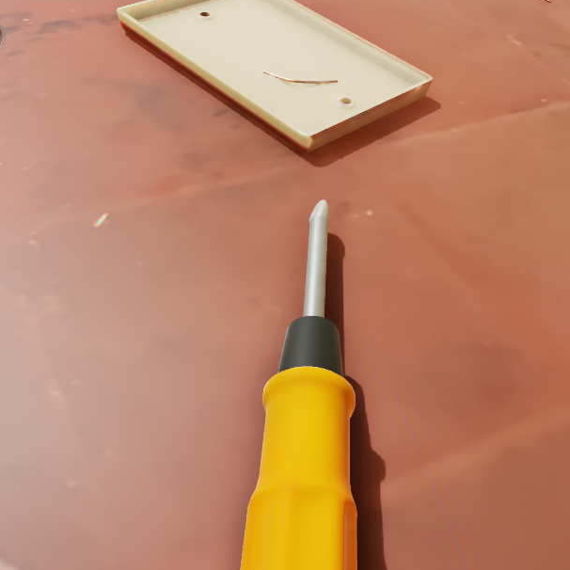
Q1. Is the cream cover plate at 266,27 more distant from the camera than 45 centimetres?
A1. no

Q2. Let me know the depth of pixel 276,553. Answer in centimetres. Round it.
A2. about 10 centimetres

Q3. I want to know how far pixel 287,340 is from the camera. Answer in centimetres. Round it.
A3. about 14 centimetres

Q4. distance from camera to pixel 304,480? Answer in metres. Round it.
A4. about 0.11 metres

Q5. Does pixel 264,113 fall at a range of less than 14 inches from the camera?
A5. yes

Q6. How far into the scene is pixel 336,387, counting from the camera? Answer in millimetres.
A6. about 128 millimetres

